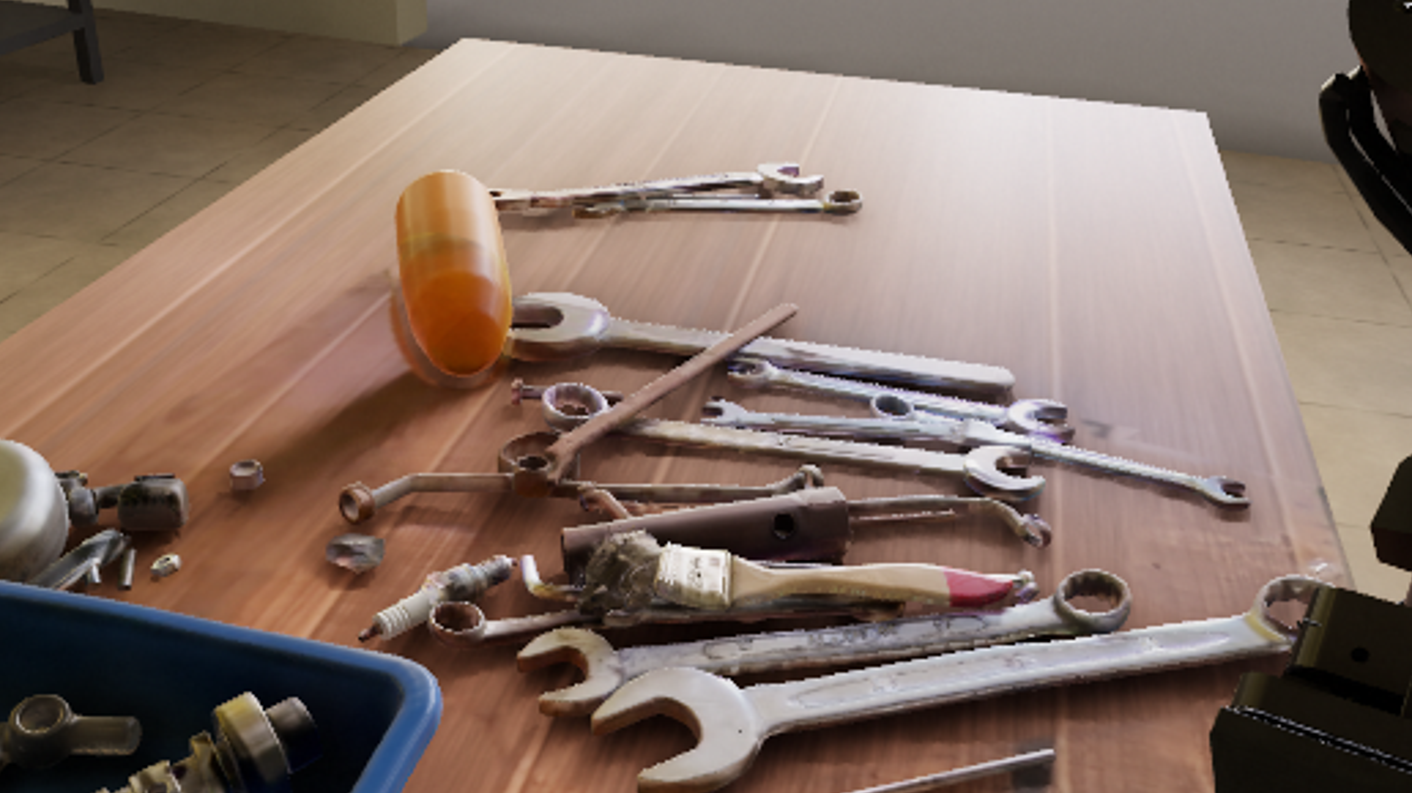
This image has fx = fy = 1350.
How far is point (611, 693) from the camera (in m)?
0.395
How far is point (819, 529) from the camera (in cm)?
45.9
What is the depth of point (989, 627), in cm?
43.2
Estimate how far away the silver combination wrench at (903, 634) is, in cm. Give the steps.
Actual size ≈ 17.3 cm
Edges: (583, 671), (1129, 609)
Apparent size = √((1129 - 583)² + (671 - 609)²) = 550 px
Depth = focal length · actual size / apparent size = 1350 · 17.3 / 550 = 42.5 cm
